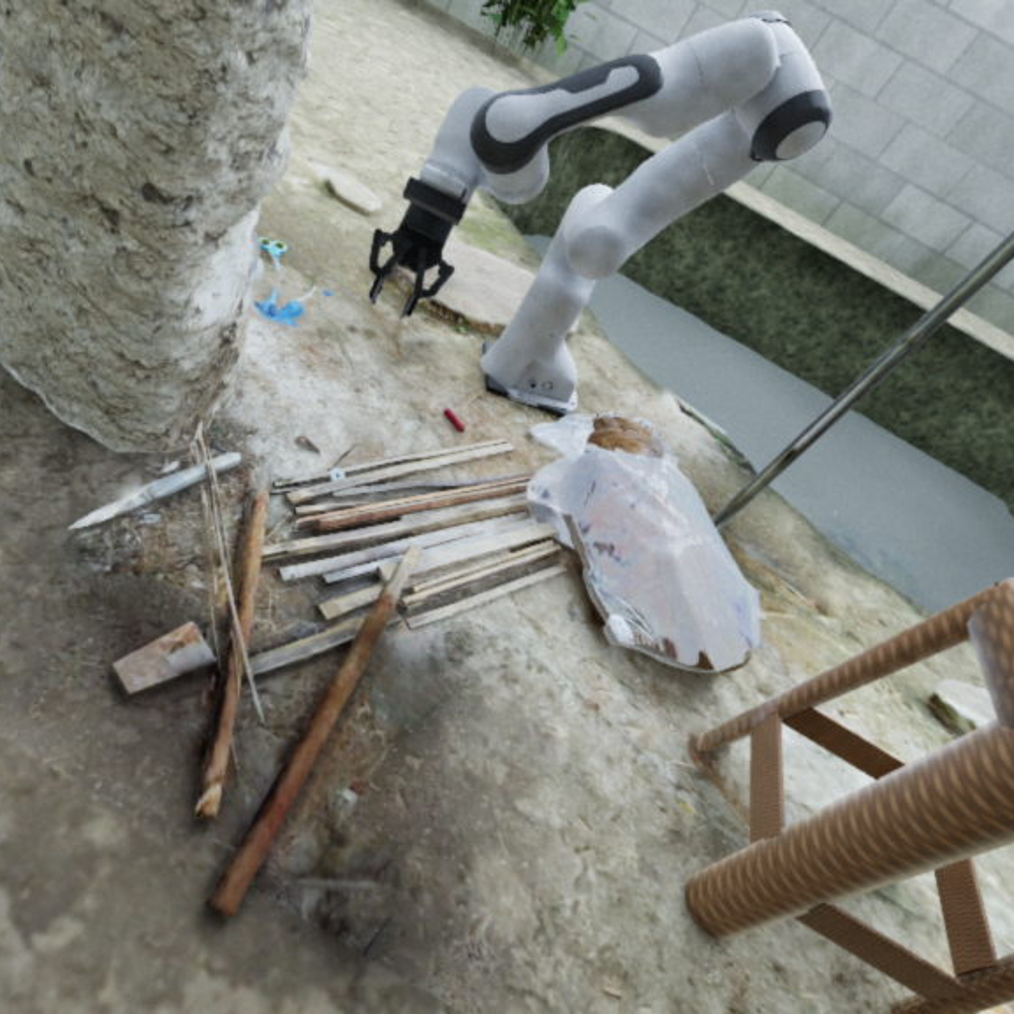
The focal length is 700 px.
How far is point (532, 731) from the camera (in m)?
0.905
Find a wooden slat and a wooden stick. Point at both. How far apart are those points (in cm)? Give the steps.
Wooden slat: at (344, 541), depth ≈ 97.7 cm
Wooden stick: at (338, 696), depth ≈ 80.1 cm
Difference in the image plane ≈ 16.9 cm
Depth difference = 97.7 − 80.1 = 17.6 cm
Straight-line distance = √(difference in the image plane² + depth difference²) = √(16.9² + 17.6²) = 24.4 cm
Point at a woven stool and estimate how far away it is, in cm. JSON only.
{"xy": [822, 849], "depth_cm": 69.8}
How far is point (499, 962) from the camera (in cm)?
70.4
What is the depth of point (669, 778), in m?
0.938
